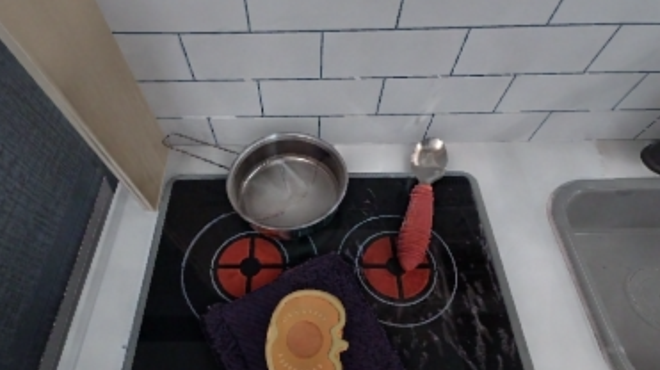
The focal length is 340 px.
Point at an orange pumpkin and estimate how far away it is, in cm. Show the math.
Pixel: (290, 344)
Opposite edges: (267, 334), (341, 351)
Apparent size = √((341 - 267)² + (351 - 334)²) = 76 px
Physical size ≈ 4.5 cm
Depth = focal length × physical size / apparent size = 340 × 4.5 / 76 = 20.1 cm
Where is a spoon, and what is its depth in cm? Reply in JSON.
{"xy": [415, 248], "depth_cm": 25.3}
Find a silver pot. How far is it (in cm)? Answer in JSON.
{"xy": [285, 207], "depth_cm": 28.8}
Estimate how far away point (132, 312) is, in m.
0.25
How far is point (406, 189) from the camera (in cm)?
29.4
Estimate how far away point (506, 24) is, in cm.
22.3
